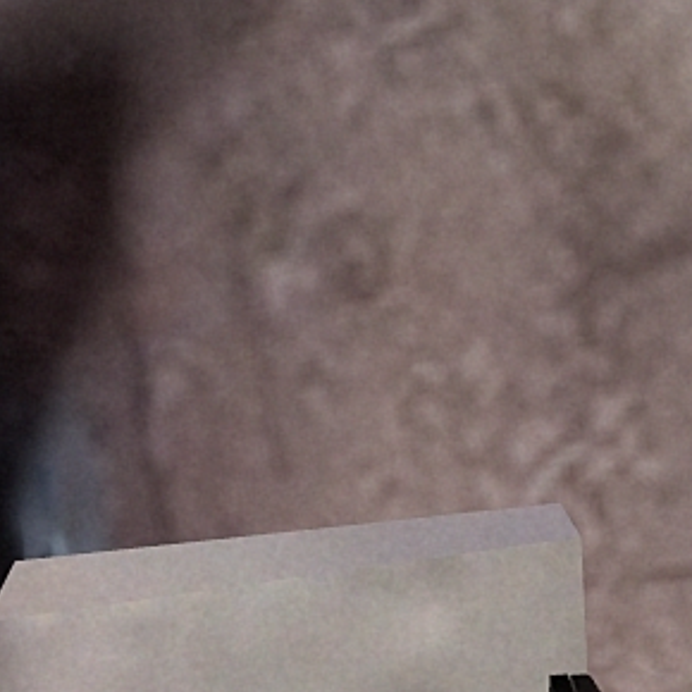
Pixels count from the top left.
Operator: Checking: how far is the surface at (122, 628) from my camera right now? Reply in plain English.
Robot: Looks like 0.101 meters.
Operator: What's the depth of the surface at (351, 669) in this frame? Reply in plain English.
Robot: Close to 0.105 meters.
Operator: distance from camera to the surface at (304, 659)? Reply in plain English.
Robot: Roughly 0.104 meters.
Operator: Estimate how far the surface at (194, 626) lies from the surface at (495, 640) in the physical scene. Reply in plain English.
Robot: 0.018 meters or so.
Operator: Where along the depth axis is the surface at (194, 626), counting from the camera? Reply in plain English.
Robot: The surface at (194, 626) sits about 0.102 meters away.
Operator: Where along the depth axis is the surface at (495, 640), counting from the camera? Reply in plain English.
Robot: Approximately 0.107 meters.
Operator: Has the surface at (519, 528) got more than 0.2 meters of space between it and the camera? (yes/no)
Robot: no
